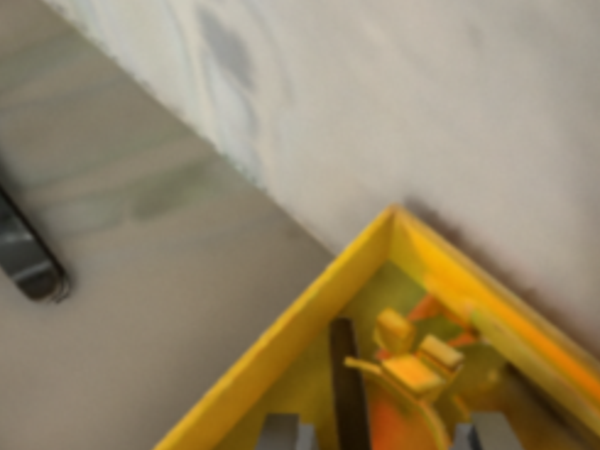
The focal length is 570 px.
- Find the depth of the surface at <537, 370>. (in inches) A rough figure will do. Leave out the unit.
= 3
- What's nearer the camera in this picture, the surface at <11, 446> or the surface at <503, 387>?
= surface at <503, 387>
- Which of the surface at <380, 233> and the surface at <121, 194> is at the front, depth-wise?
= surface at <380, 233>
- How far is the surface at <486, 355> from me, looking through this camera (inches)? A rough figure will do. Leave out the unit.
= 4
